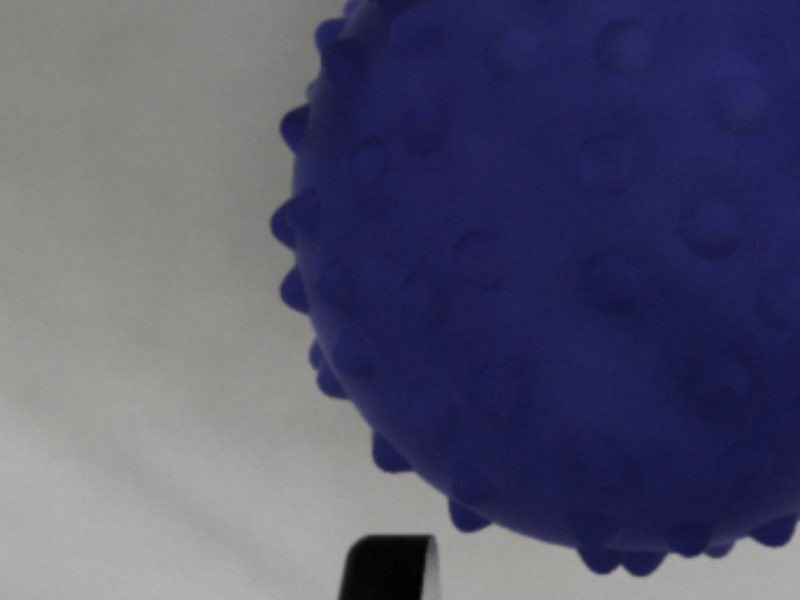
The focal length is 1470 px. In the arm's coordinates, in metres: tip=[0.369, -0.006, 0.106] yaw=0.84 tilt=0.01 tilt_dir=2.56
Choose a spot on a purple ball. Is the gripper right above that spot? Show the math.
Purple ball: at (596, 287)
Where the gripper would land: (702, 432)
Gap right in the picture ~ -0.010 m
Gap up in the picture ~ 0.016 m
Picture right, in the arm's axes = (cos(yaw), sin(yaw)) = (cos(0.84), sin(0.84)) = (0.667, 0.745)
Picture up, in the arm's axes = (-sin(yaw), cos(yaw)) = (-0.745, 0.667)
Move = gap right * picture right + gap up * picture up = -0.010 * (0.667, 0.745) + 0.016 * (-0.745, 0.667) = (-0.019, 0.003) m
Goal = tip + move = (0.369, -0.006) + (-0.019, 0.003) = (0.350, -0.003) m
Length of the move = sqrt((-0.019)**2 + 0.003**2) = 0.019 m
Lined up (within 0.02 m)? 0.019 < 0.02, so yes
